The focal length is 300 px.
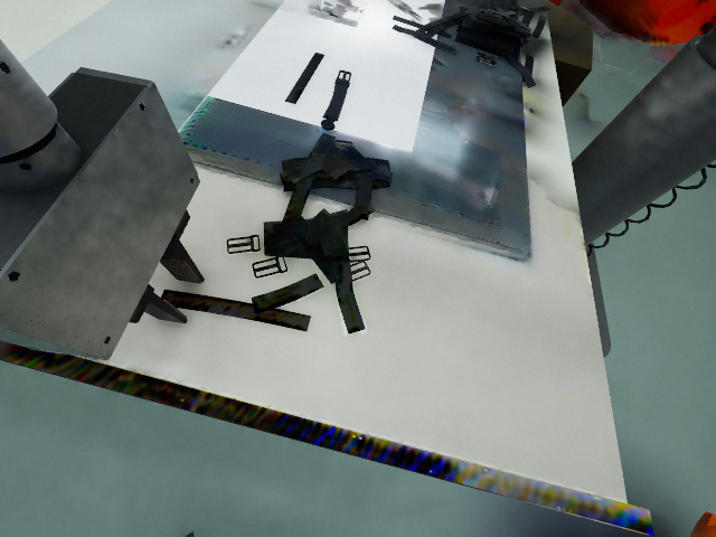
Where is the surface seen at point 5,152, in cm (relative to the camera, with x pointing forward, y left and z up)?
(11.6, 13.6, 4.5)

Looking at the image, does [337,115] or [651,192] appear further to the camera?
[651,192]

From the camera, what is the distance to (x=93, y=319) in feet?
0.537

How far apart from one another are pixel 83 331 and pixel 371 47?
60.6 cm

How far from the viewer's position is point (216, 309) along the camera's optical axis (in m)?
0.299

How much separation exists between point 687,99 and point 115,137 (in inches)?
26.17

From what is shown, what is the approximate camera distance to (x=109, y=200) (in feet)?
0.527

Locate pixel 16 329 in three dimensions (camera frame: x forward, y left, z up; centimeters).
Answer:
(12.5, 14.2, -2.5)

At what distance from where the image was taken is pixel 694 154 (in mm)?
453

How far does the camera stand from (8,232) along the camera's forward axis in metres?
0.125

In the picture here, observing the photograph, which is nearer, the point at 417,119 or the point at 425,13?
the point at 417,119

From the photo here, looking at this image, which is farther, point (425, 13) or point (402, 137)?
point (425, 13)

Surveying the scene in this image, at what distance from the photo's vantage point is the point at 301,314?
0.307 meters

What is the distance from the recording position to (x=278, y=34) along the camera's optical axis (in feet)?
1.728

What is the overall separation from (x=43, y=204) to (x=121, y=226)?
0.132ft

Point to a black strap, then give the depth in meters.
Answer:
(303, 319), 0.305 meters

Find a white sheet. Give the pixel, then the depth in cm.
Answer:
[388, 57], 53.7 cm

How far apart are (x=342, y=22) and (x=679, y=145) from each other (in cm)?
59.8

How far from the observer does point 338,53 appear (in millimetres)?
523
